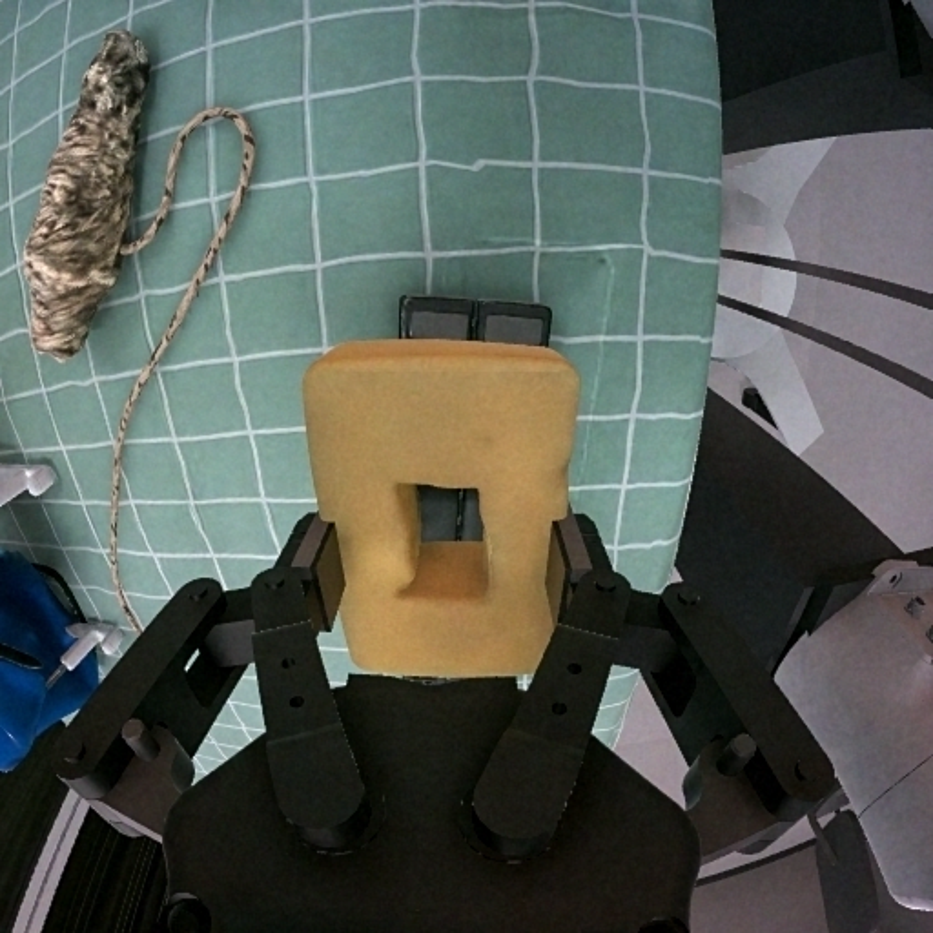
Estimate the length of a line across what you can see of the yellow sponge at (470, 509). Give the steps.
True size ≈ 6.7 cm
Edges: (317, 502), (566, 514)
Size in pixels = √((566 - 317)² + (514 - 502)²) = 249 px
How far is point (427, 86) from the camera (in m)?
0.153
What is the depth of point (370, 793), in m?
0.059
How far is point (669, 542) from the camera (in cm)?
25.6
